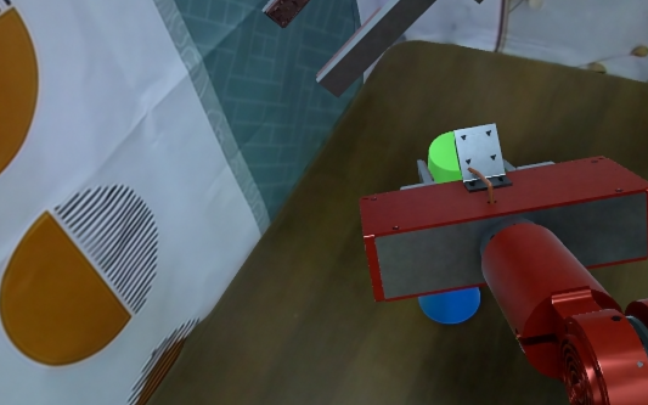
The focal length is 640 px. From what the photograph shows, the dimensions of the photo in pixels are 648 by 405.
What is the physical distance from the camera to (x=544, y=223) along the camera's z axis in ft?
1.160

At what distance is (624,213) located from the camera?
35.1cm

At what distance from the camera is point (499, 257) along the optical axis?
31.5 cm

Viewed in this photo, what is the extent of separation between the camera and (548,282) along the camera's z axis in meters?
0.268

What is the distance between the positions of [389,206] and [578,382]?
0.595ft

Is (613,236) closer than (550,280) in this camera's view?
No

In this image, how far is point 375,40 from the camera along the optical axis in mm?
368

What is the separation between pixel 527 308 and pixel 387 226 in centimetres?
11.4

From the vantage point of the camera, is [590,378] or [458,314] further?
[458,314]

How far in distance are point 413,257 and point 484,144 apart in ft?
0.325

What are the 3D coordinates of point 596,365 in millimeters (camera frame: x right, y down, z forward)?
(92, 55, 214)

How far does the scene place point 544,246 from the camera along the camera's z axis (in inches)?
11.85

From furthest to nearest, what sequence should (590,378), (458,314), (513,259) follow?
(458,314) → (513,259) → (590,378)

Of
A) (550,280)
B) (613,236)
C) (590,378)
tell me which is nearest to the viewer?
(590,378)

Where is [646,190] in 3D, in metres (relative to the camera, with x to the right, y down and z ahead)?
(0.177, -0.007, 0.347)

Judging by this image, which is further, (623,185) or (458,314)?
(458,314)

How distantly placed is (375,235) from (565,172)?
134mm

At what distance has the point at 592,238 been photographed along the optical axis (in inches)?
14.02

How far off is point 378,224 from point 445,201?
0.155 feet

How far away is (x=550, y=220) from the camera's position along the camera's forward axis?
35.3cm

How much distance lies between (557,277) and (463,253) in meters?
0.093

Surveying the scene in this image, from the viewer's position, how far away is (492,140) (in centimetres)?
41.0

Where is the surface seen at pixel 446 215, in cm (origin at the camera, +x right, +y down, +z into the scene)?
(7.0, 0.8, 36.4)
